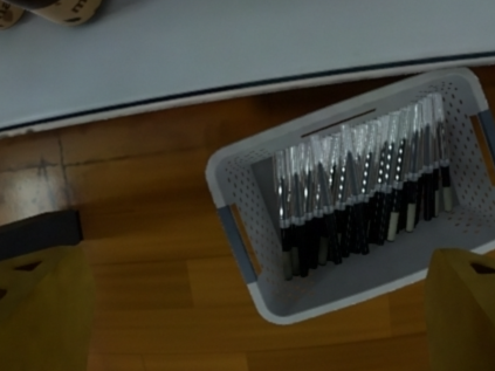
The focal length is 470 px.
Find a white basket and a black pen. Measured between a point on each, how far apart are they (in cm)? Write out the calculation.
White basket: at (368, 275), depth ≈ 41.3 cm
Black pen: at (413, 131), depth ≈ 45.3 cm
Offset across the image ≈ 14.4 cm
Depth offset = 45.3 - 41.3 = 4.0 cm
Distance = √(offset across the image² + depth offset²) = √(14.4² + 4.0²) = 14.9 cm
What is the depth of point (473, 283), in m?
0.069
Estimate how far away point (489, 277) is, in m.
0.071
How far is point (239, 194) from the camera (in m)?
0.435
